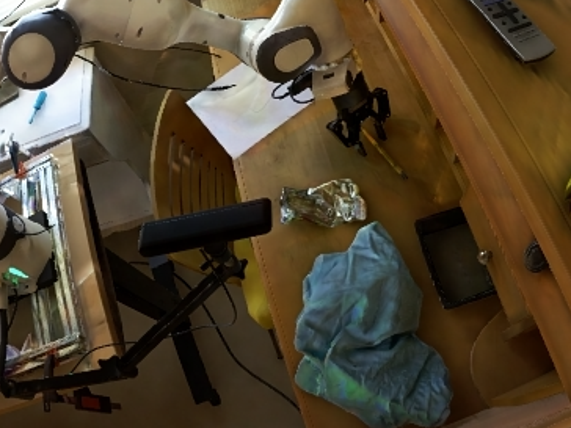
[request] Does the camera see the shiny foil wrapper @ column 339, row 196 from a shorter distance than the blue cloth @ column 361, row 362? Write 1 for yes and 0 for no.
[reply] 0
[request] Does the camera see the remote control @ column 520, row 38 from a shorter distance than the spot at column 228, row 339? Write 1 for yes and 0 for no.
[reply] 1
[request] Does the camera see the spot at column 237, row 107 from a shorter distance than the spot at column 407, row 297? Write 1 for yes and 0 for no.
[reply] 0
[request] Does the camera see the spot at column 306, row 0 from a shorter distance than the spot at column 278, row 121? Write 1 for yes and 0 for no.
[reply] 1
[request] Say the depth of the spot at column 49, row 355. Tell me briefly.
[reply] The depth of the spot at column 49, row 355 is 86.4 centimeters.
